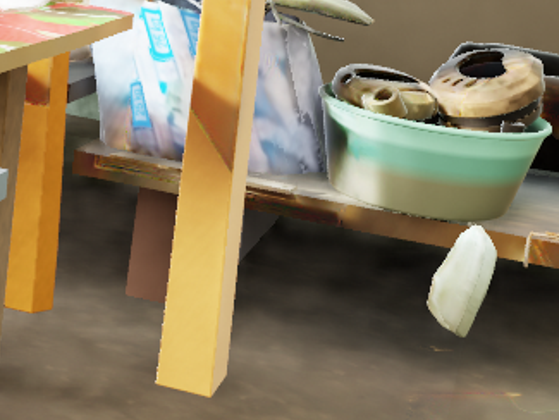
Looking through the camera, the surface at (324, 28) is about 1.76 metres away.
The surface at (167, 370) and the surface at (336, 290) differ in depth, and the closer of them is the surface at (167, 370).
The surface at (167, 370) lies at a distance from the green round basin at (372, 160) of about 0.28 metres.
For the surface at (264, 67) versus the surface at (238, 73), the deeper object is the surface at (264, 67).
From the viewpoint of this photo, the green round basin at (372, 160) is 1.23 metres away.
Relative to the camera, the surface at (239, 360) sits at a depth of 1.25 metres.
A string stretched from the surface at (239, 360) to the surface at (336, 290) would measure 0.29 metres.
